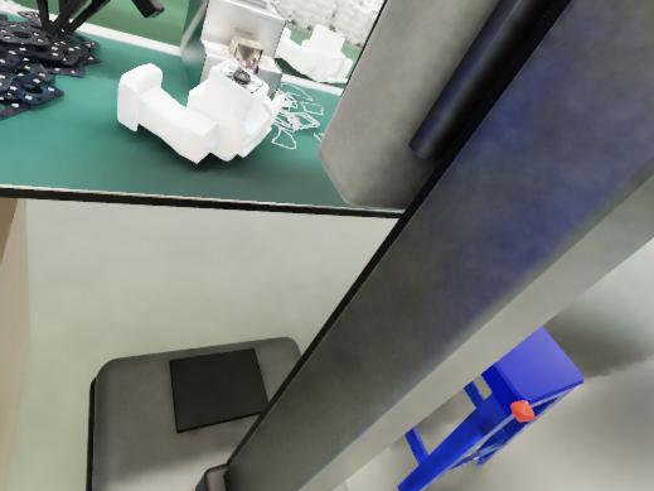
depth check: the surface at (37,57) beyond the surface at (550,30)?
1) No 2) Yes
2) Yes

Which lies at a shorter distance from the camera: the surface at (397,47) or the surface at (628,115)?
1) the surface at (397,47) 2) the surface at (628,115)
2) the surface at (628,115)

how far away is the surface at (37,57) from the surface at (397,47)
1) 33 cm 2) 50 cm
2) 50 cm

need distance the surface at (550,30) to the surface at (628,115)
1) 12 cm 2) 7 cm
2) 7 cm

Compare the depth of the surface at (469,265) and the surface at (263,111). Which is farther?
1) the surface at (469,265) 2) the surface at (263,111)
2) the surface at (263,111)

